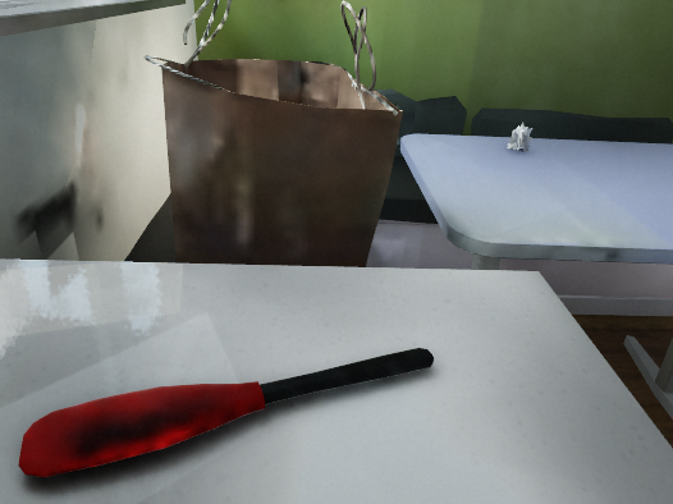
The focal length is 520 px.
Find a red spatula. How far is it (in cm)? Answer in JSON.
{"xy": [73, 438], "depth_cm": 24.8}
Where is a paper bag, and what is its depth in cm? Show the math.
Location: (306, 191)
Edge pixels: (165, 117), (400, 122)
Size in pixels = sqrt((400 - 165)**2 + (122 - 117)**2) = 235 px
True size ~ 22.5 cm
Depth = focal length * true size / size in pixels = 520 * 22.5 / 235 = 49.8 cm
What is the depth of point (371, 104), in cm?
63.3
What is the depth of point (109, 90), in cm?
117.7
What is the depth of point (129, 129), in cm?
131.7
